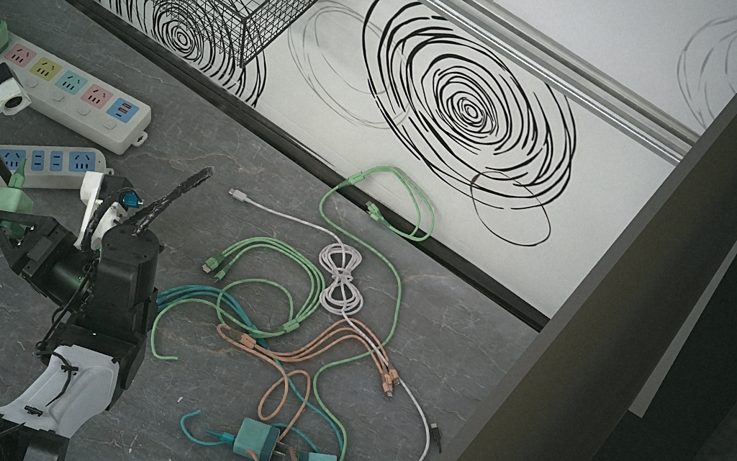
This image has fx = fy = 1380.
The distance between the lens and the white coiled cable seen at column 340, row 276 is 1.8 m.
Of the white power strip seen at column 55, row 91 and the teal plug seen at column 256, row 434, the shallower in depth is the teal plug.
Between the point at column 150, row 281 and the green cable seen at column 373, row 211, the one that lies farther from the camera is the green cable seen at column 373, row 211.
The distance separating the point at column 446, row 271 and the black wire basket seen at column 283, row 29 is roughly 0.4 m.
